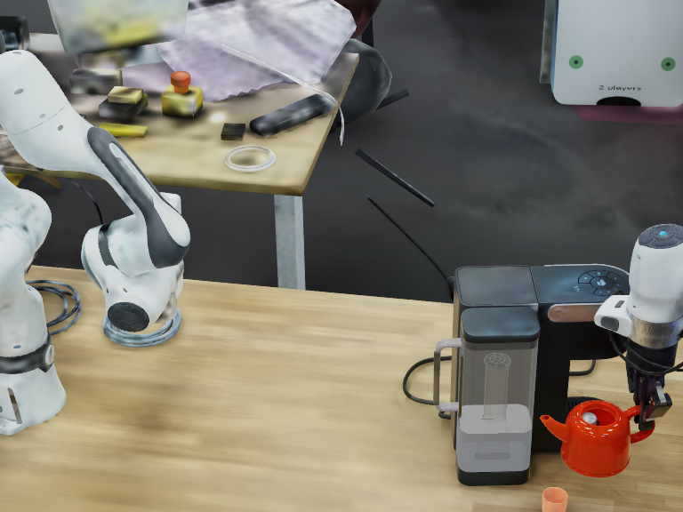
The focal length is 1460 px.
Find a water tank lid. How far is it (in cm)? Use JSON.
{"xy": [478, 318], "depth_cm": 229.8}
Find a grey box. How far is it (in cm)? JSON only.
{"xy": [90, 85], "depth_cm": 351.0}
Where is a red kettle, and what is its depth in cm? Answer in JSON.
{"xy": [608, 452], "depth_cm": 227.5}
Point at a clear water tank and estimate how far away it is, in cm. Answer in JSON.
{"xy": [480, 438], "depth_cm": 236.7}
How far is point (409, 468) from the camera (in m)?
2.465
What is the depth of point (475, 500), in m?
2.393
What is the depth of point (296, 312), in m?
2.866
